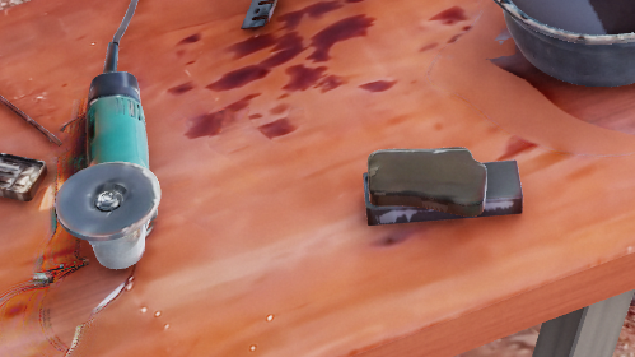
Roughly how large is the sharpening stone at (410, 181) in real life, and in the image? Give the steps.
Actual size ≈ 11.5 cm
Edges: (367, 181), (487, 181)
Apparent size = 487 - 367 = 120 px
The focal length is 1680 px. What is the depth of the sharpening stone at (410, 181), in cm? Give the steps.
Depth = focal length × actual size / apparent size = 1680 × 11.5 / 120 = 161.0 cm
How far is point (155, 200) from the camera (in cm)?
159.4
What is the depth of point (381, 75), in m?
1.801
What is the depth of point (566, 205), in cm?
164.7
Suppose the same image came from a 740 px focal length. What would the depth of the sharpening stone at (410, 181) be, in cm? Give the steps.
Depth = focal length × actual size / apparent size = 740 × 11.5 / 120 = 70.9 cm
